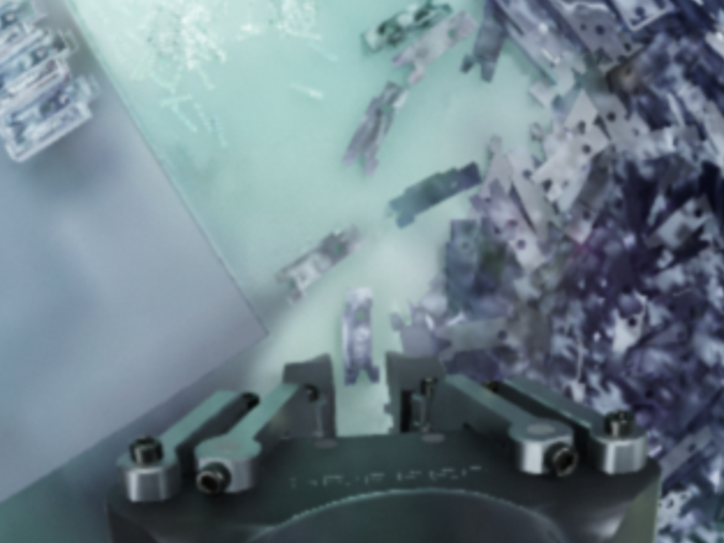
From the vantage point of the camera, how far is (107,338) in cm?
24.6

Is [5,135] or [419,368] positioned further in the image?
[5,135]

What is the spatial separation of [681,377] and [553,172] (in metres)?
0.086

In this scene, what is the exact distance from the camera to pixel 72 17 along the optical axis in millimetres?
246

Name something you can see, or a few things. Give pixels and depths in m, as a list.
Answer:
- clear housing [17,58]: 0.238 m
- small insert [352,350]: 0.248 m

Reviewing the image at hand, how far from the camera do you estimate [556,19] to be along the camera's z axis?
0.821 feet

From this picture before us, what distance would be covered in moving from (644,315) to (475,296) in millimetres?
59

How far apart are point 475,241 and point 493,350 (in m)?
0.038

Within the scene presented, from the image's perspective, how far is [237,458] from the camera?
4.61 inches

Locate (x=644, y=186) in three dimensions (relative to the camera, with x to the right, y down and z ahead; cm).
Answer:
(9.5, -2.7, 24.3)

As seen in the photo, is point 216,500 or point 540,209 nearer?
point 216,500

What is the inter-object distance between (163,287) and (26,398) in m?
0.064

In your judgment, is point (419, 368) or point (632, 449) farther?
point (419, 368)

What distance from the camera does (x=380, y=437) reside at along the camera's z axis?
141 millimetres

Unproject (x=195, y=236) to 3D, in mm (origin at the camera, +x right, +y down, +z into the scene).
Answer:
(-55, -11, 248)

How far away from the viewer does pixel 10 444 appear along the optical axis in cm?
24.4

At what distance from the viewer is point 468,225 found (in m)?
0.249

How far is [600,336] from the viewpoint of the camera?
0.828 ft
